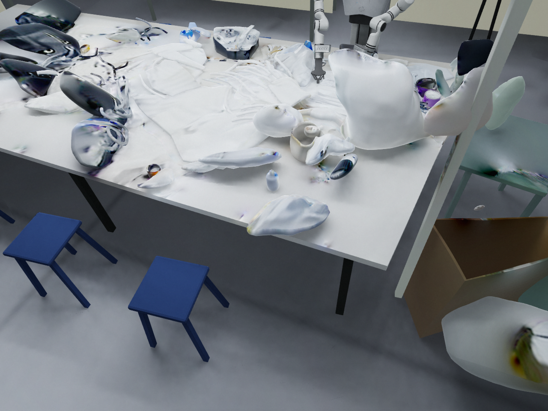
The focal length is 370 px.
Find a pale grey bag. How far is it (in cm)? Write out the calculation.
Position in the image: (278, 222)
Endpoints: (251, 219), (329, 211)
Span in the image = sqrt((329 - 251)^2 + (219 - 211)^2) = 78 px
True span ≈ 34.3 cm
Depth = focal length * true span / span in the image = 370 * 34.3 / 78 = 162.7 cm
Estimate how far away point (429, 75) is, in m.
2.274
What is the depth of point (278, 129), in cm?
183.6
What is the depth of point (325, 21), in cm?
219.4
